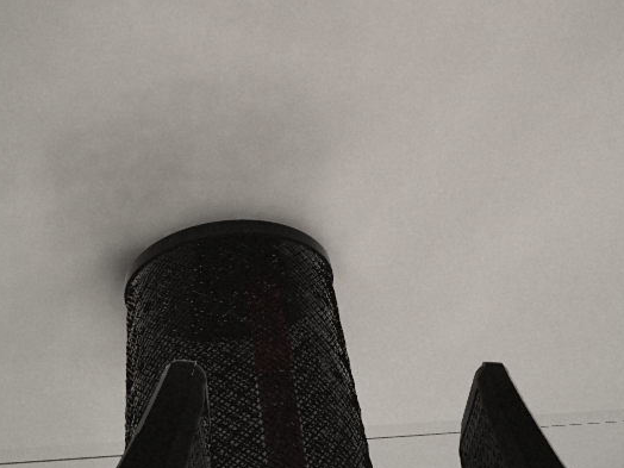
- If I'm looking through this camera, how far away is the spot at (425, 220) in cm? A rough figure will do. Don't use digits.
- twenty-four centimetres
- What's the camera's distance to the spot at (124, 218) in cm? A rough figure will do. Don't use digits.
- twenty-one centimetres
- How far is the spot at (216, 138) from me, looking through this camera in cm? A rough figure will do. Don't use digits.
- eighteen centimetres
- The spot at (604, 27): more than 32 centimetres from the lens or not?
- no
- Using depth, how far is the spot at (604, 27) from the spot at (139, 42) in cm? A rough figure will do. Don't use digits.
- thirteen centimetres
- How much distance separates the camera from the spot at (195, 169) in cm? A rough figure will do. Don't use digits.
- nineteen centimetres
- Does the spot at (148, 69) sit beyond the 9 centimetres mark from the camera?
- yes
- Can you estimate how far the spot at (216, 138) is from the spot at (425, 220) in cm? A rough figure will do. Don't use digits.
- nine centimetres
